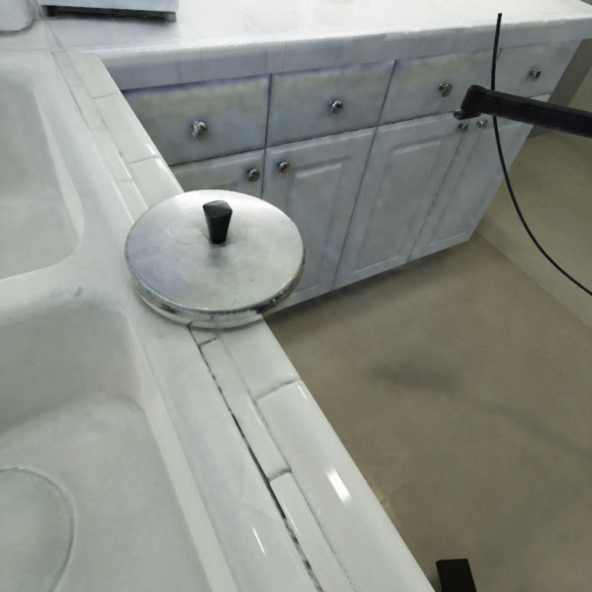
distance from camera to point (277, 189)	40.6 in
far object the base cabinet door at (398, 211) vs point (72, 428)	The base cabinet door at (398, 211)
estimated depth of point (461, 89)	43.8 in
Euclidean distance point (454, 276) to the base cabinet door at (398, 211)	21.6 in
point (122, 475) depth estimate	17.6 in
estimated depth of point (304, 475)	10.9 in
